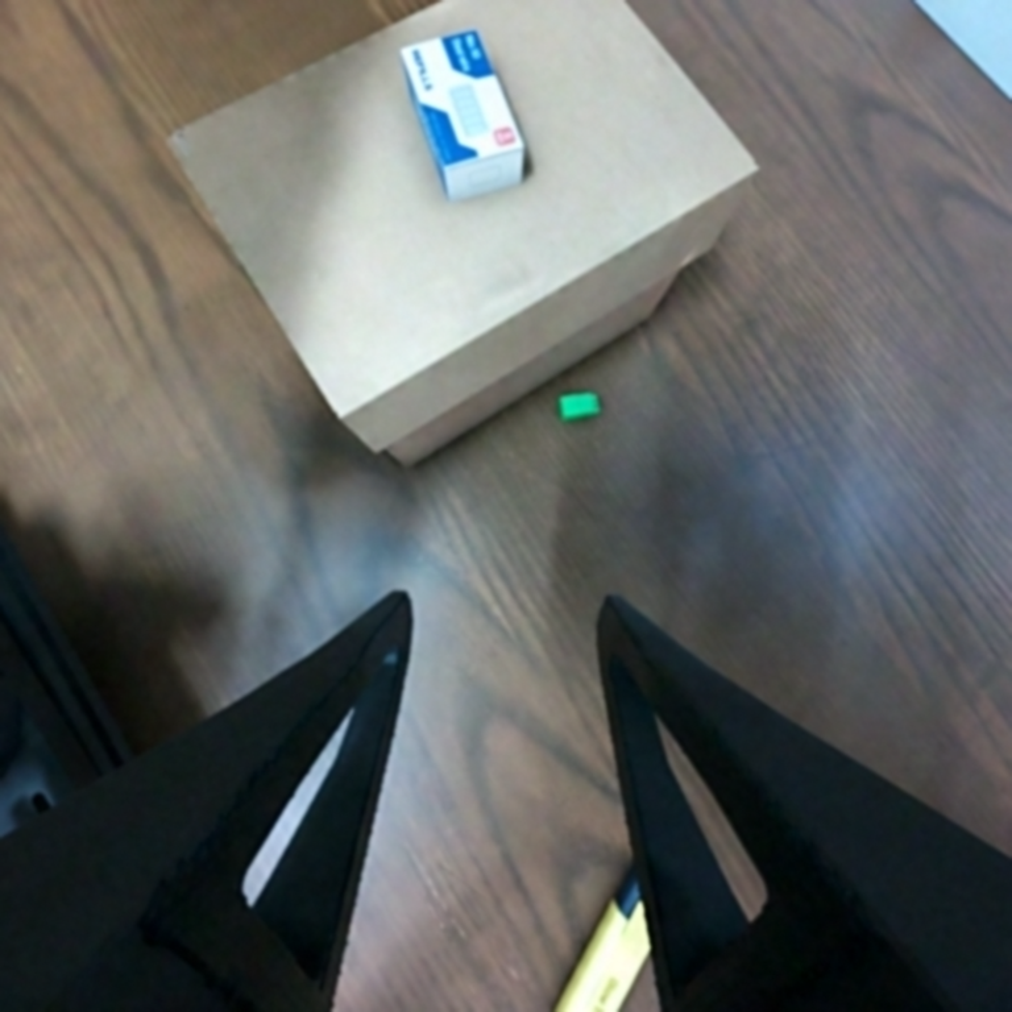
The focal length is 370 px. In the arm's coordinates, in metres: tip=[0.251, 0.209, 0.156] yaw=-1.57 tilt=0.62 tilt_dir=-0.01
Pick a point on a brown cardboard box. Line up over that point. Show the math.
Brown cardboard box: at (347, 135)
Going straight down, the gripper lands at: (500, 577)
Gap right in the image: about -0.067 m
Gap up in the image: about 0.180 m
Image right, in the arm's axes = (cos(yaw), sin(yaw)) = (cos(-1.57), sin(-1.57)) = (0.001, -1.000)
Image up, in the arm's axes = (-sin(yaw), cos(yaw)) = (1.000, 0.001)
Move = gap right * image right + gap up * image up = -0.067 * (0.001, -1.000) + 0.180 * (1.000, 0.001) = (0.180, 0.067) m
Target = tip + move = (0.251, 0.209) + (0.180, 0.067) = (0.431, 0.276) m
Length of the move = sqrt(0.180^2 + 0.067^2) = 0.192 m
Lined up to begin with (within 0.02 m)? 0.192 >= 0.02, so no
